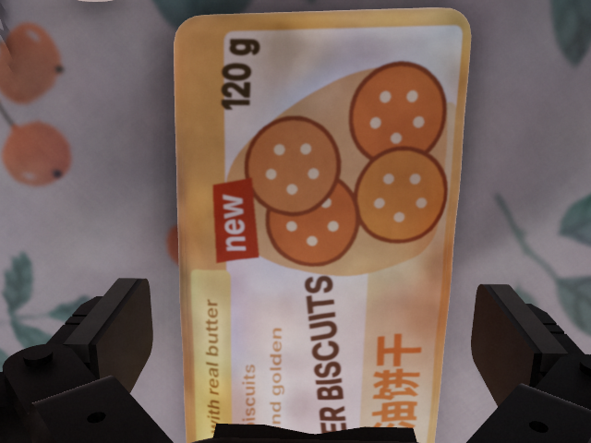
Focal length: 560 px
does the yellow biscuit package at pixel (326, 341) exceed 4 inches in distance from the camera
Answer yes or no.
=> Yes
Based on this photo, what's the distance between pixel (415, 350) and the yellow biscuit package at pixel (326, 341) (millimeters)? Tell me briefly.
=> distance from pixel (415, 350) to the yellow biscuit package at pixel (326, 341) is roughly 26 millimeters
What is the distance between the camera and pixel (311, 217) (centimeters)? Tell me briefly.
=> Relative to the camera, pixel (311, 217) sits at a depth of 14.7 centimeters.
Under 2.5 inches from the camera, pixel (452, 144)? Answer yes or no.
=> No
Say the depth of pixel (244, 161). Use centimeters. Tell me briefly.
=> Pixel (244, 161) sits 14.4 centimeters from the camera.
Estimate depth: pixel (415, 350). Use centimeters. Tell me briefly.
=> The distance from the camera to pixel (415, 350) is 15.9 centimeters.
